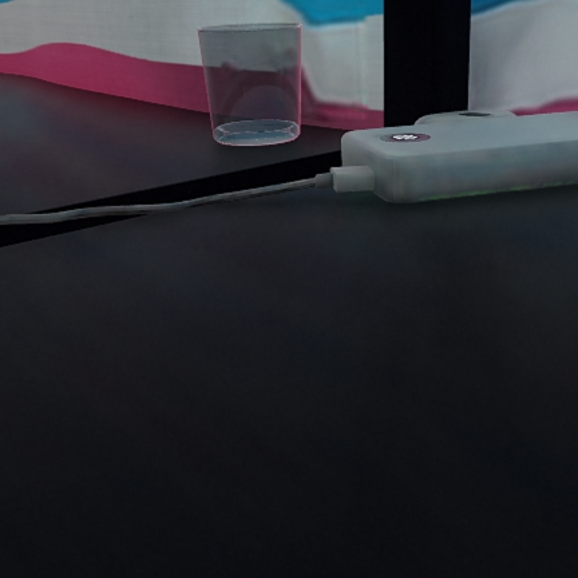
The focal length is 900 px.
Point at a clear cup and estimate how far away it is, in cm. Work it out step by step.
Position in the image: (244, 88)
Opposite edges: (206, 84), (300, 84)
Span in the image = 300 - 206 = 94 px
Actual span: about 5.5 cm
Distance = focal length * actual span / span in the image = 900 * 5.5 / 94 = 52.7 cm
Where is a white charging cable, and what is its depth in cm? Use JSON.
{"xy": [361, 178], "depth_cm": 36.5}
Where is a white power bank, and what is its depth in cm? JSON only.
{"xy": [522, 149], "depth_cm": 36.7}
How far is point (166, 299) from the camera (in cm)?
26.6
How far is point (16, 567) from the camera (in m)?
0.15
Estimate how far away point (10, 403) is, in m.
0.20
